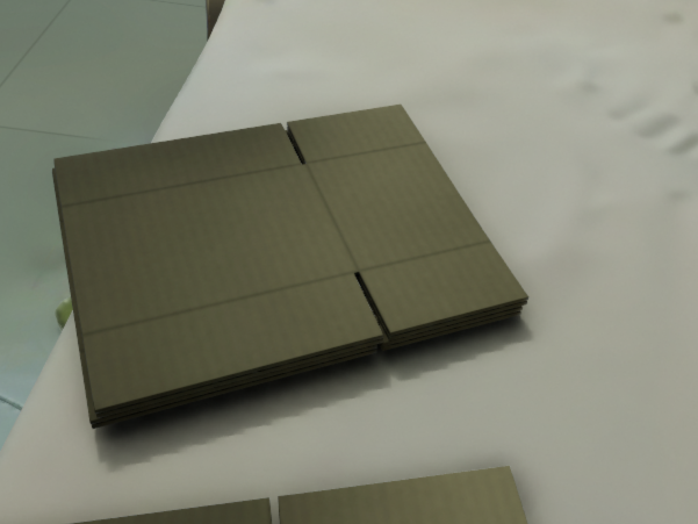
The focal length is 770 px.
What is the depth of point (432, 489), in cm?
32.0
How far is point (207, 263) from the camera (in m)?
0.38
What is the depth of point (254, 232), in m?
0.40
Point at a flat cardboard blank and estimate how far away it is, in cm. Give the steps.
Position in the image: (222, 260)
Edge pixels: (74, 288), (477, 221)
Span in the image = √((477 - 74)² + (288 - 221)²) = 409 px
Actual span ≈ 20.8 cm
Distance from the camera = focal length · actual span / span in the image = 770 · 20.8 / 409 = 39.2 cm
